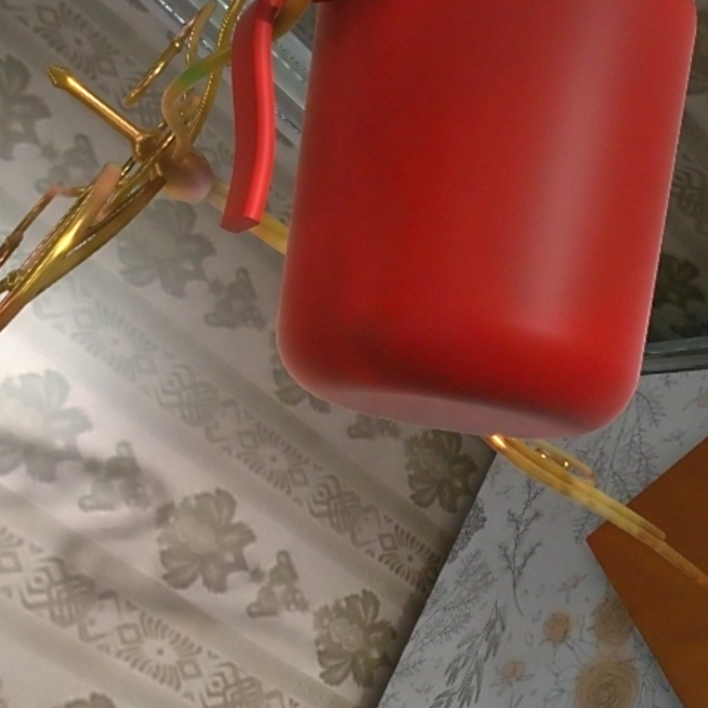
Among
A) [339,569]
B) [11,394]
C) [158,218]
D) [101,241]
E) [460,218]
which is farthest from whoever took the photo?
[339,569]

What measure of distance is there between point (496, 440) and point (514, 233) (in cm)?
15.3

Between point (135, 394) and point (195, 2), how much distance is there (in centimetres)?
25.0

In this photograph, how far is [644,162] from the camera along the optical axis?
0.16 metres

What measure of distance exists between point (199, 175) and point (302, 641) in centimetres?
42.0

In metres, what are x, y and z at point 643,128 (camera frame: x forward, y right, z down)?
(0.159, 0.053, -0.041)

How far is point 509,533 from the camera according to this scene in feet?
1.97

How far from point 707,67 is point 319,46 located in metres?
0.35

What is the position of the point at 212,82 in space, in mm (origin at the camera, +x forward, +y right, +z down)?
(248, -40, -77)

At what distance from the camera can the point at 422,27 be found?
15.6 centimetres

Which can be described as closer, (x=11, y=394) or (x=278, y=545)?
(x=11, y=394)

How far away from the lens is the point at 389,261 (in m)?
0.15

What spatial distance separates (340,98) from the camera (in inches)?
6.50

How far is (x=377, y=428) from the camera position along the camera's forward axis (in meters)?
0.65

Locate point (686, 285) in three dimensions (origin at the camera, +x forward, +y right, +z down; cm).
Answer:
(61.4, 23.2, -4.8)

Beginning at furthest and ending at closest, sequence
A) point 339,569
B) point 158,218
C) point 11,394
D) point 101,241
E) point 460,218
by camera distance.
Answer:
1. point 339,569
2. point 158,218
3. point 11,394
4. point 101,241
5. point 460,218

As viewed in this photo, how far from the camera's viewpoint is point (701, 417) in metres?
0.54

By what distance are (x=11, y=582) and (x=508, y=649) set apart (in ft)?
0.97

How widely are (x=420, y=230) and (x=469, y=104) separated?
0.93 inches

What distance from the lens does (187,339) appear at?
1.882ft

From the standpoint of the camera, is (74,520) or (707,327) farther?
(707,327)

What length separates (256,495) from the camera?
58.8 cm

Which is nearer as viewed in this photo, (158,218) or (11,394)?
(11,394)
